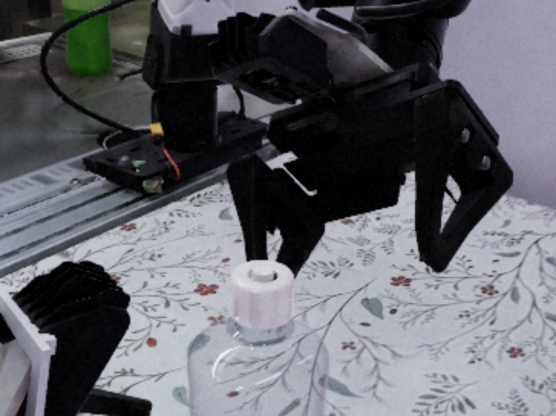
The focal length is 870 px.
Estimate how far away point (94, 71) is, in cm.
115.3
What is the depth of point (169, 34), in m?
0.809
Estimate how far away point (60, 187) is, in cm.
83.3
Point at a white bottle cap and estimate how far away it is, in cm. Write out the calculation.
Pixel: (270, 295)
Edges: (261, 260), (261, 328)
Span in the image = 328 - 260 = 68 px
Actual span ≈ 3.1 cm
Depth = focal length * actual span / span in the image = 870 * 3.1 / 68 = 39.7 cm
